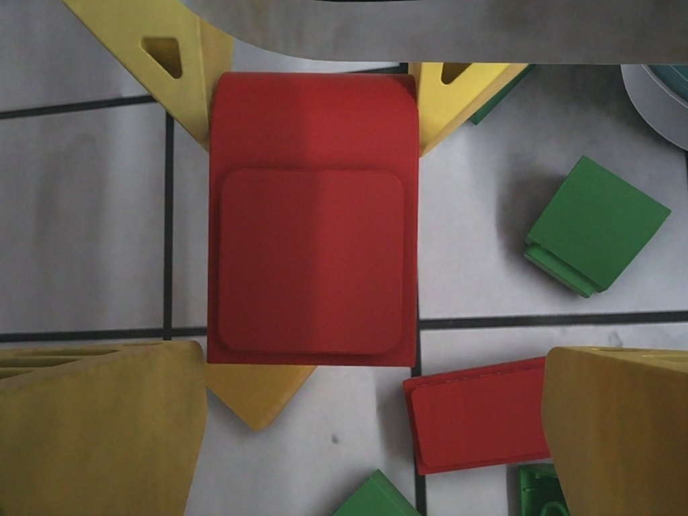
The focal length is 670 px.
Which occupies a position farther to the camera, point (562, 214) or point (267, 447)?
point (267, 447)

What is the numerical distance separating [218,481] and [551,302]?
0.143 metres

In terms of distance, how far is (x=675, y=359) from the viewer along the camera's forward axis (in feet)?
0.277

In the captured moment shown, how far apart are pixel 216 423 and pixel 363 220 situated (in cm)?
18.8

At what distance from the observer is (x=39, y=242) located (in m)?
0.290

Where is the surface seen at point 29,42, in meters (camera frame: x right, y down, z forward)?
(-0.143, -0.098, 0.305)

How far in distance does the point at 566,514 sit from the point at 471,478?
0.123 feet

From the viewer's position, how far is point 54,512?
54 millimetres

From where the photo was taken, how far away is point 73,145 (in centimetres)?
29.3

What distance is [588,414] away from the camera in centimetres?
8.9

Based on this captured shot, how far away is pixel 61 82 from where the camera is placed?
0.298 metres

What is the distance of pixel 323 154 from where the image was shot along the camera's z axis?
0.101 m

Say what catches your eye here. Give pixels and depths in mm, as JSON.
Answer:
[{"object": "red toy brick", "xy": [294, 181], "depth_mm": 97}, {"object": "green toy brick", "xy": [580, 230], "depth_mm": 219}]

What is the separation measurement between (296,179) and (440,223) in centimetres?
16.3

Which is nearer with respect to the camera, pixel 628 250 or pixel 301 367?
pixel 628 250

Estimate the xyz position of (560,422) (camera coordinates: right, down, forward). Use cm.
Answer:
(3.2, 2.4, 10.0)

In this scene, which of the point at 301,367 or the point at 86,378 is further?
the point at 301,367

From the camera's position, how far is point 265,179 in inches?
3.80
